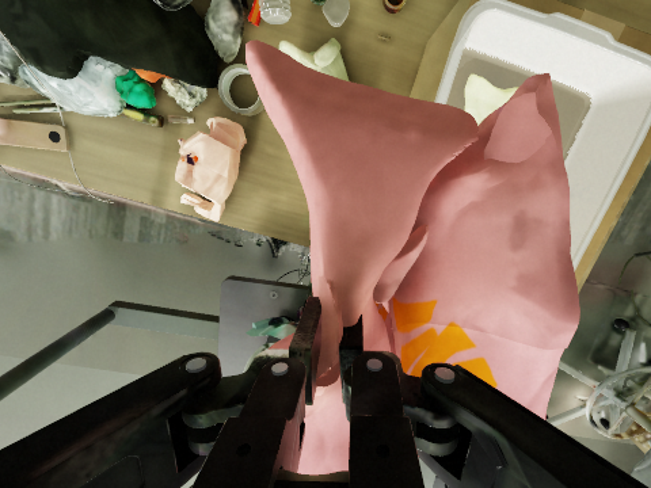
Prompt: which is nearer, the peach cloth at (217, 175) or the surface at (334, 396)
Response: The surface at (334, 396) is the nearer one.

Prompt: How far does the crumpled plastic bag at (95, 86) lie from the point of view of this shot?
Response: Somewhere near 65.3 cm.

Prompt: depth of the surface at (467, 438)
Response: Roughly 7.9 cm from the viewpoint.

